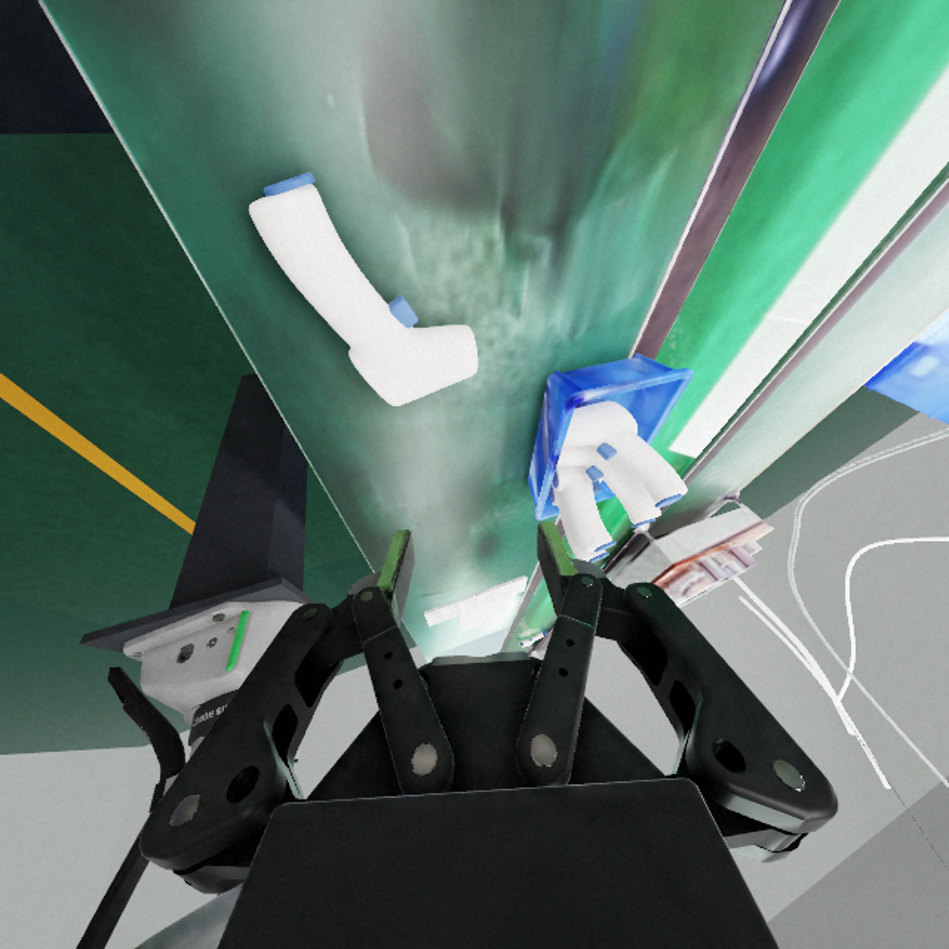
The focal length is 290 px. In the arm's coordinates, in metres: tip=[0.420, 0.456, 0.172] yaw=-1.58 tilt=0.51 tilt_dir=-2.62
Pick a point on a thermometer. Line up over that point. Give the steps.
Thermometer: pixel (344, 291)
Spot straight below the gripper: (422, 396)
Offset right in the picture: about -0.032 m
Offset up in the picture: about 0.084 m
Picture right, in the arm's axes = (cos(yaw), sin(yaw)) = (cos(-1.58), sin(-1.58)) = (-0.009, -1.000)
Picture up, in the arm's axes = (-sin(yaw), cos(yaw)) = (1.000, -0.009)
Move = offset right * picture right + offset up * picture up = -0.032 * (-0.009, -1.000) + 0.084 * (1.000, -0.009) = (0.084, 0.031) m
New position = tip + move = (0.420, 0.456) + (0.084, 0.031) = (0.504, 0.487) m
Distance to move = sqrt(0.084^2 + 0.031^2) = 0.090 m
Lined up before the move (within 0.02 m)? 0.090 >= 0.02, so no
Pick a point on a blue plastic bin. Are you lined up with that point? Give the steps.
Blue plastic bin: pixel (607, 381)
Spot straight below the gripper: (422, 396)
Offset right in the picture: about 0.178 m
Offset up in the picture: about -0.022 m, after correcting for the viewing angle (in raw pixels, the point is above the landing spot)
Picture right, in the arm's axes = (cos(yaw), sin(yaw)) = (cos(-1.58), sin(-1.58)) = (-0.009, -1.000)
Picture up, in the arm's axes = (-sin(yaw), cos(yaw)) = (1.000, -0.009)
Move = offset right * picture right + offset up * picture up = 0.178 * (-0.009, -1.000) + (-0.022) * (1.000, -0.009) = (-0.024, -0.178) m
New position = tip + move = (0.420, 0.456) + (-0.024, -0.178) = (0.396, 0.278) m
Distance to move = sqrt((-0.024)^2 + (-0.178)^2) = 0.180 m
Lined up (within 0.02 m)? 0.180 >= 0.02, so no
